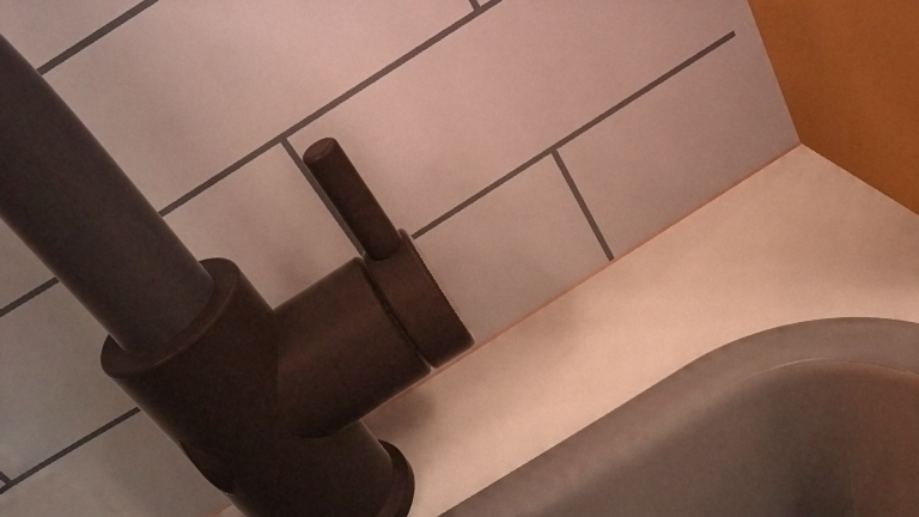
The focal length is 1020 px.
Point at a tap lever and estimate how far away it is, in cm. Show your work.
Location: (428, 302)
Endpoints: (318, 140), (455, 358)
Size in the image = √((455 − 318)² + (358 − 140)²) = 257 px
Physical size ≈ 5.1 cm
Depth = focal length × physical size / size in the image = 1020 × 5.1 / 257 = 20.2 cm
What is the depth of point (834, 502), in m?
0.214
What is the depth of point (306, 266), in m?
0.231
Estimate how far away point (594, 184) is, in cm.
24.2
